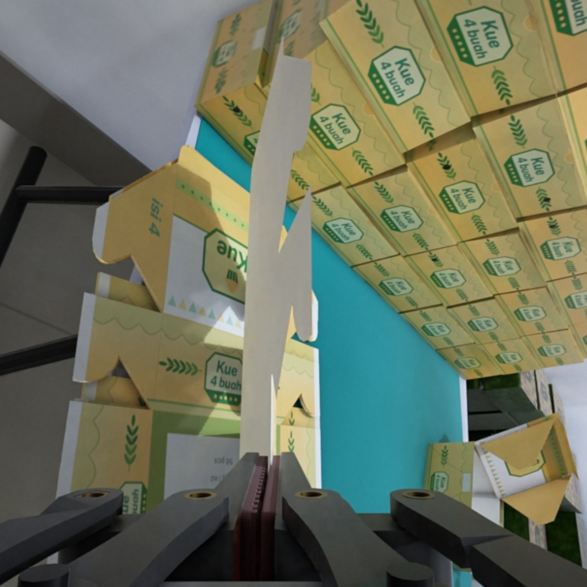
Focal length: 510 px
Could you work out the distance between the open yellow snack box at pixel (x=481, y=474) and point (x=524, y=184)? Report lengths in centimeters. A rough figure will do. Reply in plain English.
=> roughly 47 cm
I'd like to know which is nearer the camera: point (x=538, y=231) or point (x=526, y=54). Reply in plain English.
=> Should be point (x=526, y=54).
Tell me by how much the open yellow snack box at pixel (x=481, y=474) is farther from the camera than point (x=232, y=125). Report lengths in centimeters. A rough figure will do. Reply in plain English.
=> My estimate is 31 cm.
